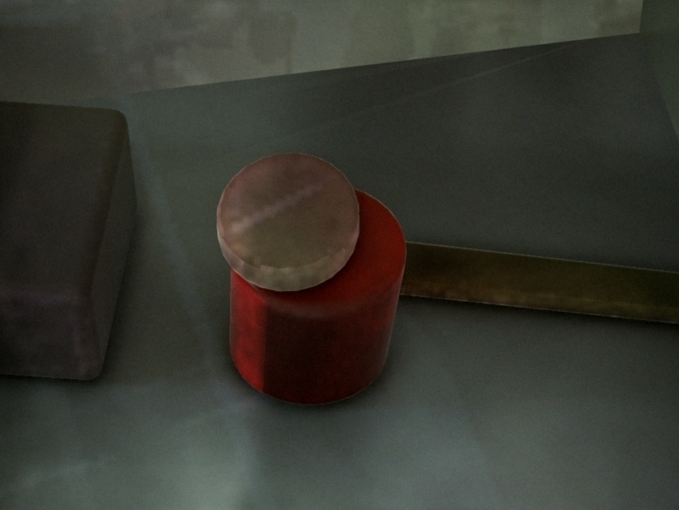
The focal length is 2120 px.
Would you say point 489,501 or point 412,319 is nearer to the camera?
point 489,501

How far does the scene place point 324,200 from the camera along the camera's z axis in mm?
817

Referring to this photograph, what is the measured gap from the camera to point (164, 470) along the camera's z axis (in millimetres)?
838

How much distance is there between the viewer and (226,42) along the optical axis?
96.0 centimetres

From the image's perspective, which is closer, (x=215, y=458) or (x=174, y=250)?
(x=215, y=458)

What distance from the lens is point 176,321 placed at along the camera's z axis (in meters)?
0.886

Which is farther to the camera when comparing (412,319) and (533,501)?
(412,319)

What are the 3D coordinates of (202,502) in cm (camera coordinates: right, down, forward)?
(-5.3, 9.6, 82.8)

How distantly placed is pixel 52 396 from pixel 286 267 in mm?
126

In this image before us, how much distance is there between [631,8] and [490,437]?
244mm

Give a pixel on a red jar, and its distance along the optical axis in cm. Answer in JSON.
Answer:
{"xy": [294, 325], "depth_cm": 81.6}

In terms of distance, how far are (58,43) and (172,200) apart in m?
0.089

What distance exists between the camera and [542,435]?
846 millimetres

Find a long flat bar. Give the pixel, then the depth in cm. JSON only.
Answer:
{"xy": [464, 269], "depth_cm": 88.5}

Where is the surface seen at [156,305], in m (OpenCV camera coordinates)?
(-0.077, 0.021, 0.892)

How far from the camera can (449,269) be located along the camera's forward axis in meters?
0.886

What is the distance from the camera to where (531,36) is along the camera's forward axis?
0.986 meters

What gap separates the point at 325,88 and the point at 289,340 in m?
0.186

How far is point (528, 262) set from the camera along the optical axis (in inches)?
34.94
